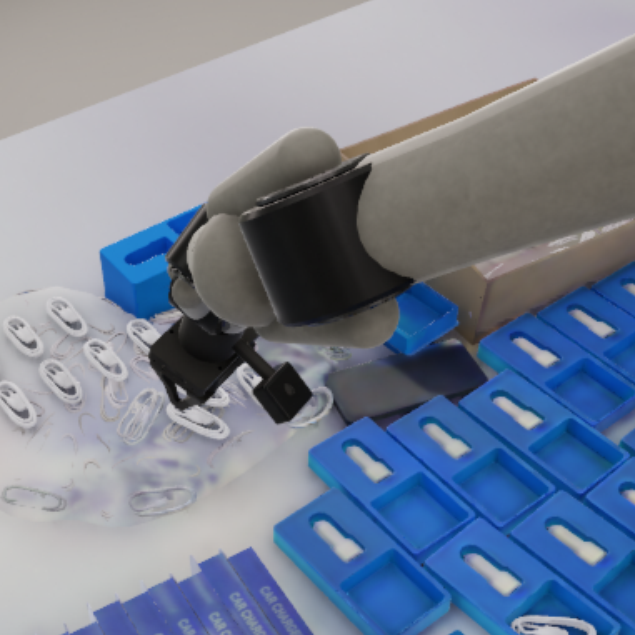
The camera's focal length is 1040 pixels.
- How far does the camera sit from the spot at pixel (492, 374)? Answer in a sentence.
- Seen from the camera, the spot at pixel (492, 374) lies at a depth of 116.3 centimeters.
- distance camera the spot at pixel (152, 109)
Answer in a sentence.
- The spot at pixel (152, 109) appears at a camera distance of 155.6 centimeters.
- Camera distance of the spot at pixel (249, 432)? Answer in a sentence.
- The distance from the camera to the spot at pixel (249, 432) is 106.4 centimeters.
- From where this photo was taken, how far away is the spot at pixel (525, 514)? Answer in a sentence.
- The photo places the spot at pixel (525, 514) at a depth of 100.0 centimeters.
- Could you check if the spot at pixel (492, 387) is closer to the camera than 56 centimeters? True or false?
- false
- how far away is the spot at pixel (254, 237) from the camera in this shot
Answer in a sentence.
- Looking through the camera, the spot at pixel (254, 237) is about 52.5 centimeters away.
